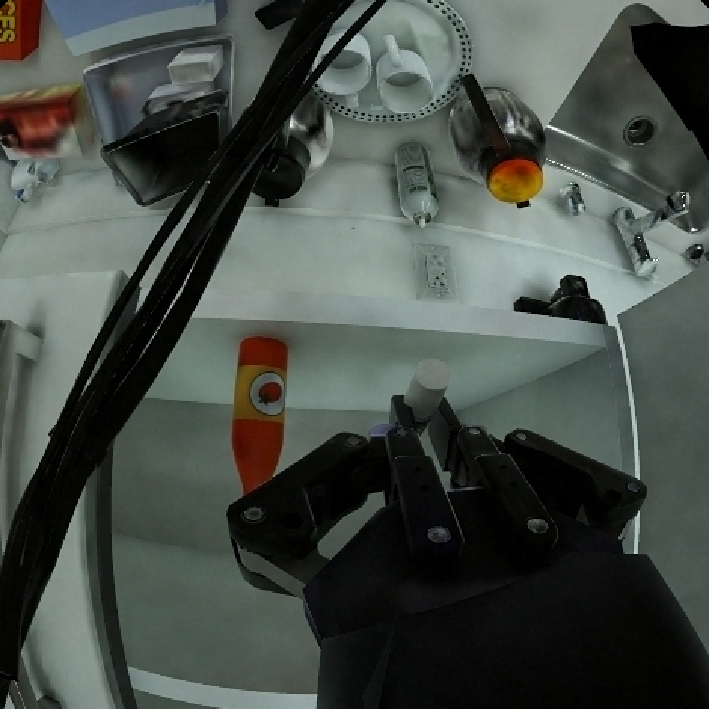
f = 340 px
Which has the larger distance to the camera, the small black block at (290, 9) or the red box at (58, 125)? Use a full sentence.
From the camera's viewpoint, the farther of the small black block at (290, 9) and the red box at (58, 125) is the red box.

Which has the larger distance to the camera, the black container at (184, 141) or the coffee carafe at (513, 128)? Use a full sentence.
From the camera's viewpoint, the farther of the black container at (184, 141) and the coffee carafe at (513, 128) is the black container.

Which has the larger distance to the camera, the white crumpled packaging at (33, 171) or point (420, 20)? Use a full sentence.
From the camera's viewpoint, the farther of the white crumpled packaging at (33, 171) and point (420, 20) is the white crumpled packaging at (33, 171).

Which has the larger distance to the camera, the small red sauce bottle at (266, 420) or point (570, 672)? Use a full sentence.
From the camera's viewpoint, the farther of the small red sauce bottle at (266, 420) and point (570, 672) is the small red sauce bottle at (266, 420).

Which has the larger distance to the camera, point (358, 159) or point (106, 580)? Use a full sentence.
From the camera's viewpoint, the farther of point (358, 159) and point (106, 580) is point (358, 159).

Which has the larger distance to the camera, point (596, 227) or point (198, 311)? Use a full sentence.
From the camera's viewpoint, the farther of point (596, 227) and point (198, 311) is point (596, 227).

So how far away from us is point (569, 192) in this picture? Tell me briefly.
Point (569, 192) appears at a camera distance of 606 mm.

